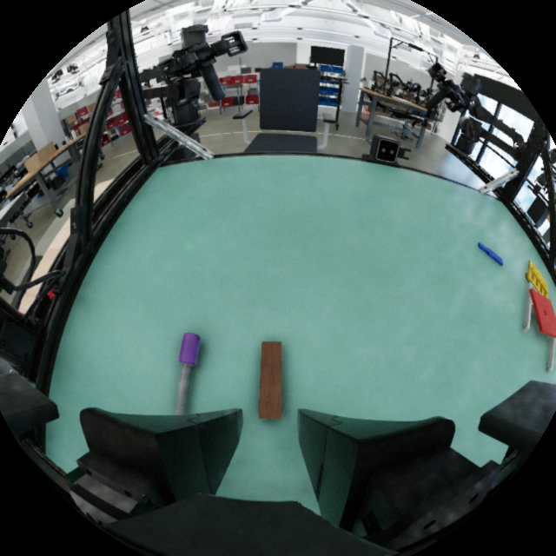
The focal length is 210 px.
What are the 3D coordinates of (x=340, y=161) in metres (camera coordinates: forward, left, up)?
(0.317, -0.107, 0.201)

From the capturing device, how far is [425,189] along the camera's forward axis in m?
0.284

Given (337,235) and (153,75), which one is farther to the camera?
(153,75)

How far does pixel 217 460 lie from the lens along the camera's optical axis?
55 mm

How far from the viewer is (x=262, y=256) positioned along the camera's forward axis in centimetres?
19.2

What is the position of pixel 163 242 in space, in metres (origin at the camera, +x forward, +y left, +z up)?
(0.205, 0.124, 0.038)

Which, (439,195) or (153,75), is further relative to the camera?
(153,75)

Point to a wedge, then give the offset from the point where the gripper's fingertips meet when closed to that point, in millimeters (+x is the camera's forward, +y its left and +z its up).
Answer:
(274, 366), offset (37, -2, 14)

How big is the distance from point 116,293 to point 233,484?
0.194 meters

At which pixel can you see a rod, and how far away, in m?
[188,341], 0.133 m

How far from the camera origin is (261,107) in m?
1.289

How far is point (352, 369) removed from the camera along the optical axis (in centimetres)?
13.5

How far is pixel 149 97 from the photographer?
1.287 ft

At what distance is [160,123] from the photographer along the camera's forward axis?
0.835ft

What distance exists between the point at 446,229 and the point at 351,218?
15.2 cm

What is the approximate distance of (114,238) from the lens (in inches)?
8.43

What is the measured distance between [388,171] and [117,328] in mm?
443

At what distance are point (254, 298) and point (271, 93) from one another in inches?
69.29
